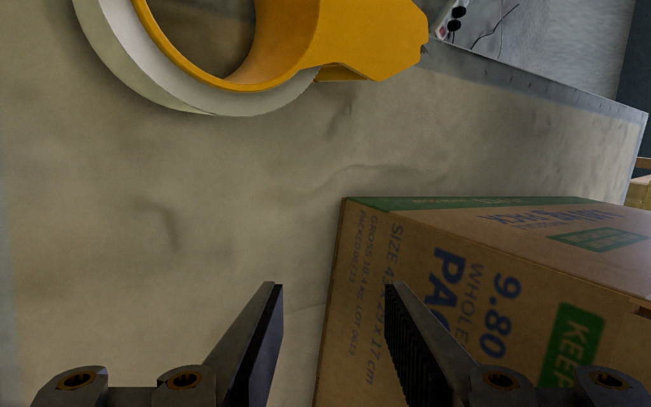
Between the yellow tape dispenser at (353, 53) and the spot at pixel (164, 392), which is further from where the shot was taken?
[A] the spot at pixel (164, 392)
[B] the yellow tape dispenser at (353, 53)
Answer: [B] the yellow tape dispenser at (353, 53)
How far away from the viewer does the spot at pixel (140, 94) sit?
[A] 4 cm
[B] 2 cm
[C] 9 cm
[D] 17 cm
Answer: [D] 17 cm
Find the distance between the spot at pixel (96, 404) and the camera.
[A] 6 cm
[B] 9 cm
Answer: [A] 6 cm
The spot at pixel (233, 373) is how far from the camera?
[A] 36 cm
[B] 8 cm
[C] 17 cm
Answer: [B] 8 cm
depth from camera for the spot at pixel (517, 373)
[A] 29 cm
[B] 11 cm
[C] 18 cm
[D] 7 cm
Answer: [D] 7 cm
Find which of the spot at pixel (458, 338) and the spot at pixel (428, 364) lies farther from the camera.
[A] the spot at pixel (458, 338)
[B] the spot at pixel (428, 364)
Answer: [A] the spot at pixel (458, 338)
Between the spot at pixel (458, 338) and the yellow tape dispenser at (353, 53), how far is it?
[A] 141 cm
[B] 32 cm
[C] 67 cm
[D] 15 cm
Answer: [D] 15 cm
